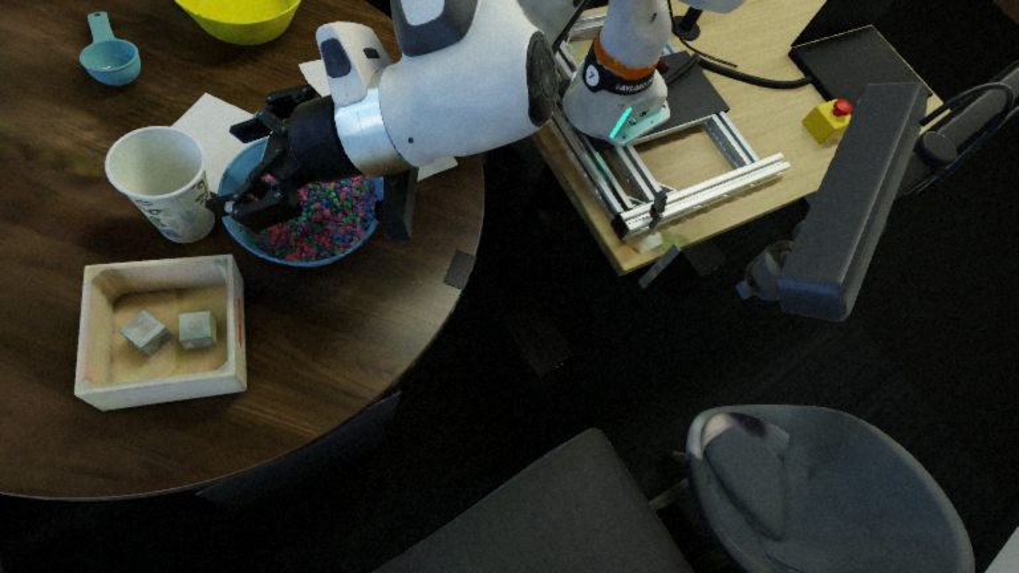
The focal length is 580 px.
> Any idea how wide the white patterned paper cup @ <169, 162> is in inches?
Approx. 3.4 inches
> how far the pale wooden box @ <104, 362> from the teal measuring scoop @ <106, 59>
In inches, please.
Approx. 16.1 inches
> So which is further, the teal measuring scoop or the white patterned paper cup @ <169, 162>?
The teal measuring scoop
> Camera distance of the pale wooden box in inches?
Approx. 22.5 inches
